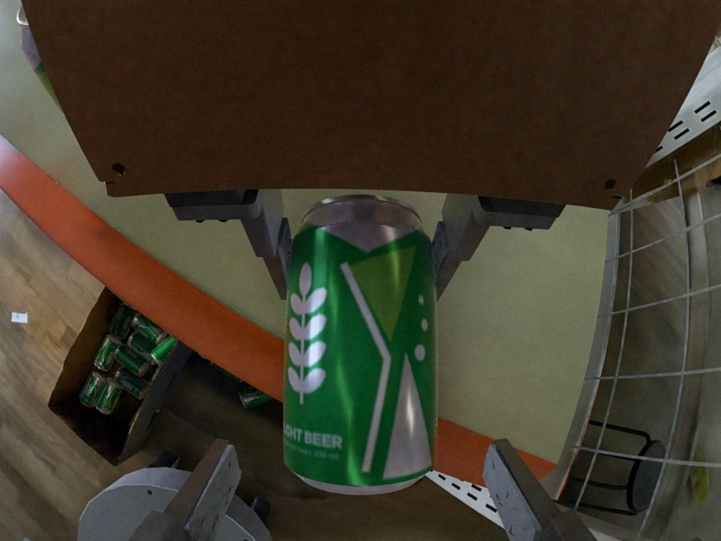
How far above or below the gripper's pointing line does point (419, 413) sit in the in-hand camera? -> 1.1 cm up
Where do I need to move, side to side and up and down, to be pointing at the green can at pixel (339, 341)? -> 0.7 cm left and 3.7 cm up
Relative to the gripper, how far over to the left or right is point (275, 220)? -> 3.1 cm left
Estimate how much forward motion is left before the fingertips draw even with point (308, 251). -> 3.9 cm
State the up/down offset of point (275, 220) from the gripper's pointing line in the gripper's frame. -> 7.6 cm up
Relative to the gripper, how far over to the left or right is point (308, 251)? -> 1.9 cm left
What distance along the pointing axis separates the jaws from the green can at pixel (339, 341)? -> 2.0 cm
